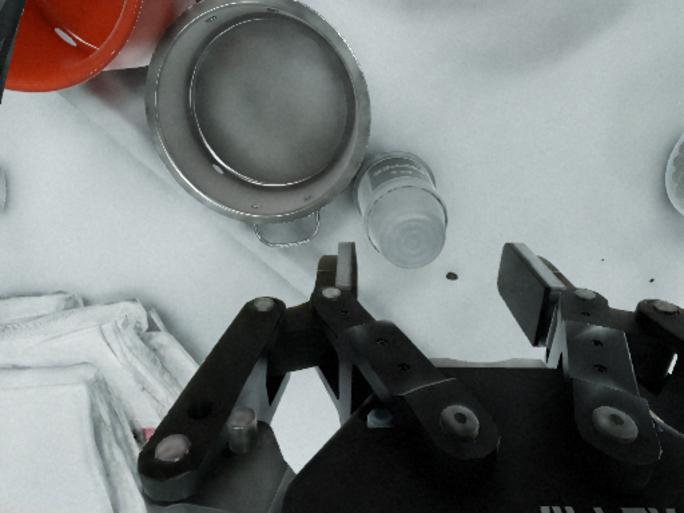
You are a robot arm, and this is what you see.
**Compute the depth of the small steel pot at (289, 134) in camera coordinates. Give it in cm. Round it. Just the number.**
23

**Compute the depth of pixel (478, 477) in camera coordinates. Give it in cm. Round it. Just the number.**
7

**Compute the depth of pixel (3, 171) in camera coordinates. Give it in cm. Round it. Just the number.**
25

**Compute the depth of pixel (229, 16) in camera coordinates. Give it in cm. Round it. Just the number.**
20

